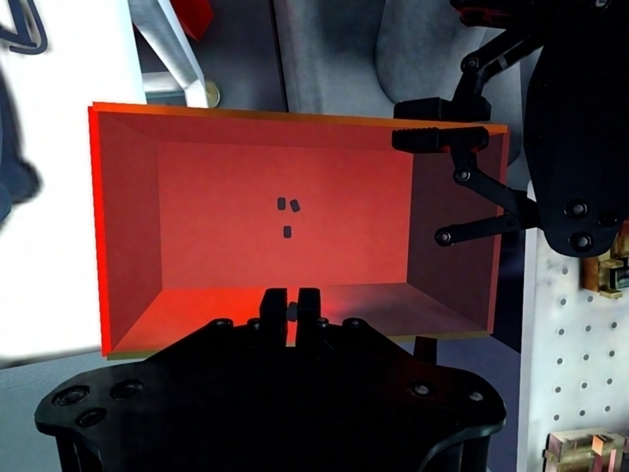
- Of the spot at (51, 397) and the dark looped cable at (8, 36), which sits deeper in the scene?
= dark looped cable at (8, 36)
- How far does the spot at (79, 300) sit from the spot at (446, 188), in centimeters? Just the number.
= 24.9
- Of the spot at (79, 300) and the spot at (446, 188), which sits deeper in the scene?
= spot at (79, 300)
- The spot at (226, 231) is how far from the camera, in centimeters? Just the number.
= 21.4
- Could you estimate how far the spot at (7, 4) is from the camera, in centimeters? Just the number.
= 22.2
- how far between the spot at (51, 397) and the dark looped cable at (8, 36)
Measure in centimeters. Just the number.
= 24.8
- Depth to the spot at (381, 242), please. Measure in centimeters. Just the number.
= 23.3
